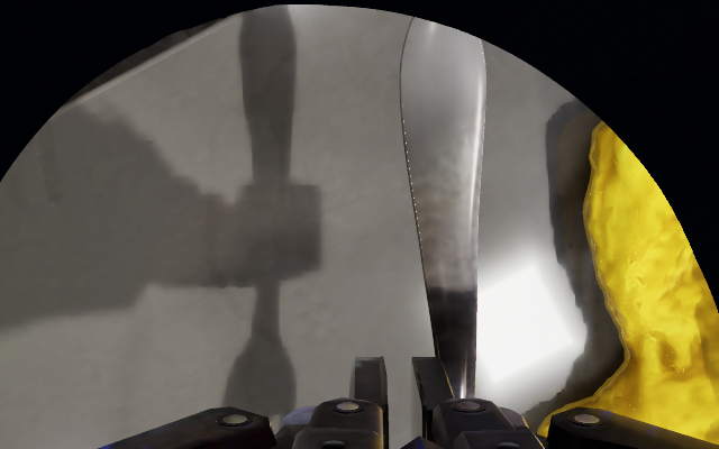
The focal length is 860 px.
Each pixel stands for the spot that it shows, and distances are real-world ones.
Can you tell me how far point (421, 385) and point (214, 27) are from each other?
7.26 inches

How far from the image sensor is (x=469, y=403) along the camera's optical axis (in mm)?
143

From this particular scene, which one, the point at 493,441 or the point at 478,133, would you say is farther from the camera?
the point at 478,133

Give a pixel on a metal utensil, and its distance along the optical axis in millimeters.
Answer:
(444, 84), 184 millimeters

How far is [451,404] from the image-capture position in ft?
0.475

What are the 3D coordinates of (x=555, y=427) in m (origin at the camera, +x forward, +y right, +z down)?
(0.136, 0.031, 0.032)

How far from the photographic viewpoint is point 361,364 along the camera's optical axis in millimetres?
180

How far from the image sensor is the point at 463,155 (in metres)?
0.186

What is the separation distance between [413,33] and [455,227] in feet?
0.140

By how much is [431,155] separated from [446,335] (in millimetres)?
39

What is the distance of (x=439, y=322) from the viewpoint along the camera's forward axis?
0.186 metres

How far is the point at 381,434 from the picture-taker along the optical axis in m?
0.132

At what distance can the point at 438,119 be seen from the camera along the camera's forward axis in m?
0.185

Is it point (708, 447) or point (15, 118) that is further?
point (708, 447)

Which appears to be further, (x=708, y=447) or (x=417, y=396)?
(x=417, y=396)

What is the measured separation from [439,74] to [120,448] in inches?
4.01

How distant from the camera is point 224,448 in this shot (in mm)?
129

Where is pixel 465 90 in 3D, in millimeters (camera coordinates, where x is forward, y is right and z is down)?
(185, 23, -29)
